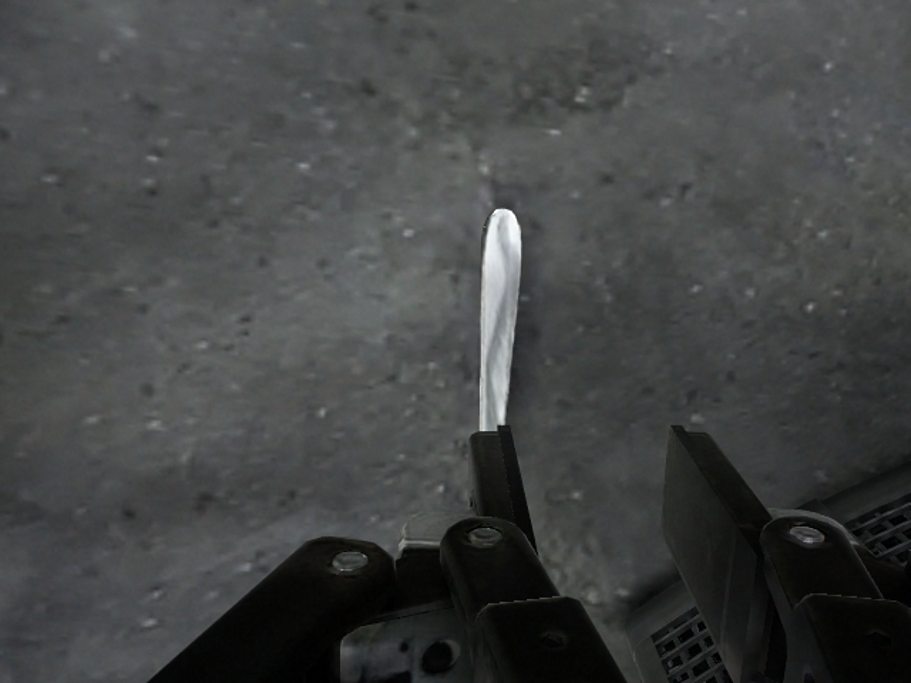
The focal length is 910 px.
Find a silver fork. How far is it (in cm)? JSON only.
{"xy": [506, 268], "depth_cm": 27.7}
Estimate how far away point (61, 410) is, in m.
0.285
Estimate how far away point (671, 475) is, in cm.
16.6
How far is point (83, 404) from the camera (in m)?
0.285
